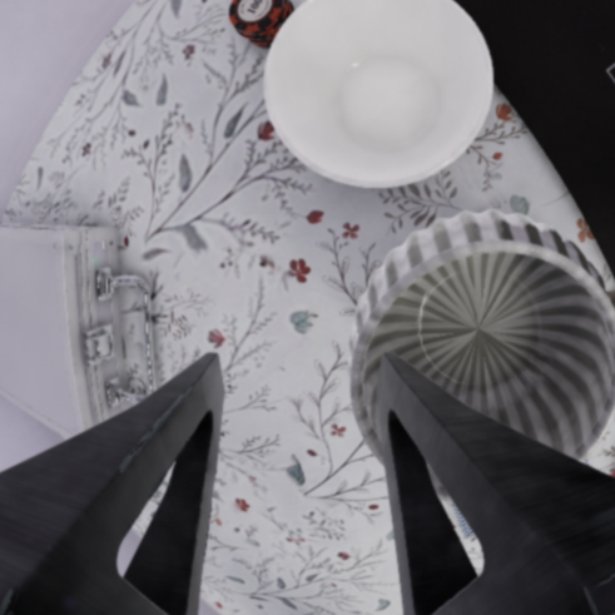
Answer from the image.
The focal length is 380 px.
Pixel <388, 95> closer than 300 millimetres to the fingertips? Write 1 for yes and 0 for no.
1
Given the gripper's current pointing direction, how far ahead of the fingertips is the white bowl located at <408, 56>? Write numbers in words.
one hundred seventy-nine millimetres
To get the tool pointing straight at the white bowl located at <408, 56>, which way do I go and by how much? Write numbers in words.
seventy millimetres to the right, ninety-two millimetres up
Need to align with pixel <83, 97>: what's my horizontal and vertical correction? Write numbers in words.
two hundred nineteen millimetres to the left, seventy-nine millimetres up
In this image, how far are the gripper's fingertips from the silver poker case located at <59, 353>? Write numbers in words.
two hundred seventy-nine millimetres
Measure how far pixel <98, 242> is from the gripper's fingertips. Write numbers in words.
two hundred sixty-eight millimetres
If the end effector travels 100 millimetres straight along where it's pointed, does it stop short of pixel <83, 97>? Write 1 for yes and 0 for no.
1
